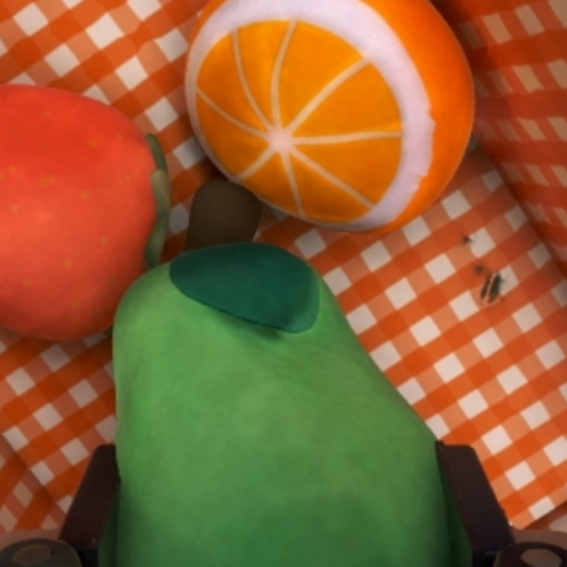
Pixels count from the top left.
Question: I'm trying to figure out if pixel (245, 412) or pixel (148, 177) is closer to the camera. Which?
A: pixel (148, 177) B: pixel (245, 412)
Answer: B: pixel (245, 412)

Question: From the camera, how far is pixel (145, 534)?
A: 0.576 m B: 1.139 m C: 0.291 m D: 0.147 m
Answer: D: 0.147 m

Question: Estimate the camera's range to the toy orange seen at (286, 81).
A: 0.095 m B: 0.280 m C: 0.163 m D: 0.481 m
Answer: C: 0.163 m

